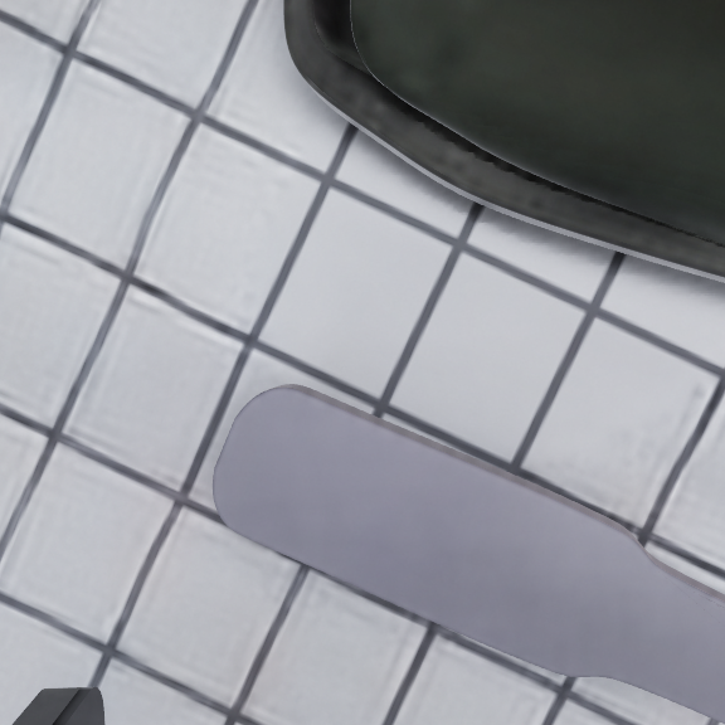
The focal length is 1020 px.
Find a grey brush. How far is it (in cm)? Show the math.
Location: (565, 577)
Endpoints: (528, 662), (593, 511)
Size in pixels = √((593 − 528)² + (662 − 511)²) = 164 px
True size ≈ 3.7 cm
Distance = focal length × true size ÷ size in pixels = 1020 × 3.7 ÷ 164 = 23.0 cm
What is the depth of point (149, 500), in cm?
27.7
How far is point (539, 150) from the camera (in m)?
0.223
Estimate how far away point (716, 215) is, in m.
0.223
